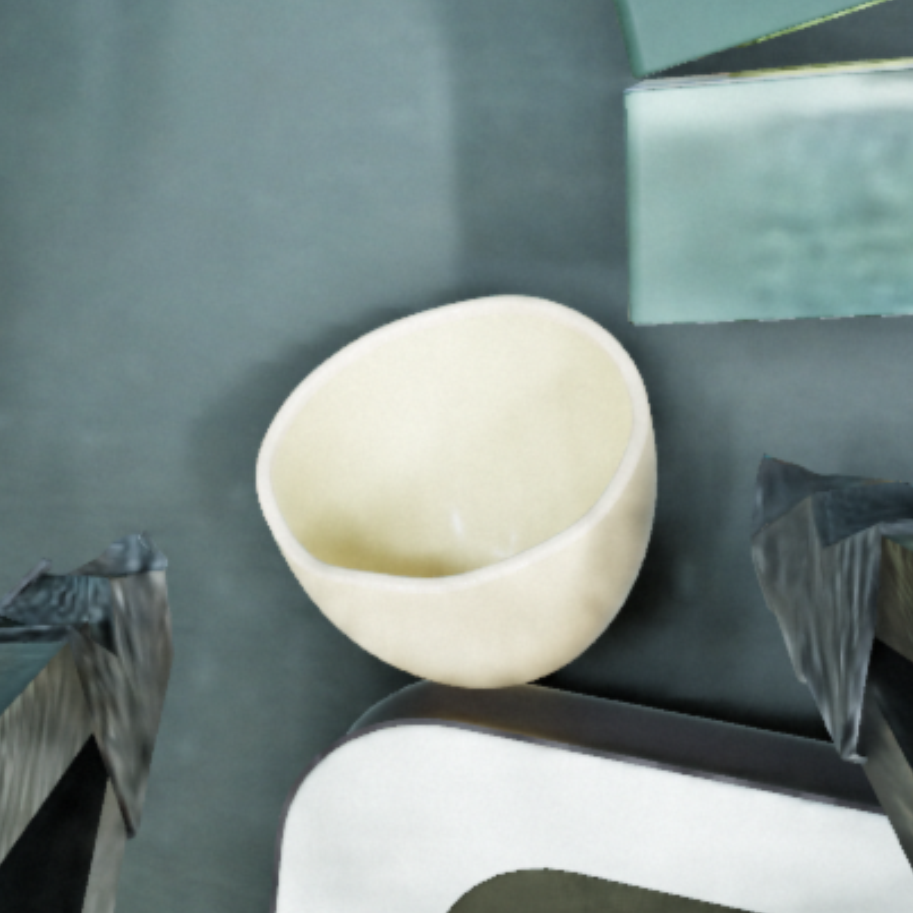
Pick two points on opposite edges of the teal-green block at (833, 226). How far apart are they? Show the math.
True span: about 2.4 cm
Opposite edges: (828, 63), (837, 316)
Apparent span = sqrt((837 - 828)^2 + (316 - 63)^2) = 253 px
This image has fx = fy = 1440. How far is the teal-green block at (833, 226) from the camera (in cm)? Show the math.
Distance = focal length * true span / apparent span = 1440 * 2.4 / 253 = 13.7 cm
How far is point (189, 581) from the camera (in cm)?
20.1
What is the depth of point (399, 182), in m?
0.18
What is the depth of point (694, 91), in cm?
12.9
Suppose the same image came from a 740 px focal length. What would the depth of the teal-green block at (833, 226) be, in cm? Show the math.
Distance = focal length * true span / apparent span = 740 * 2.4 / 253 = 7.0 cm
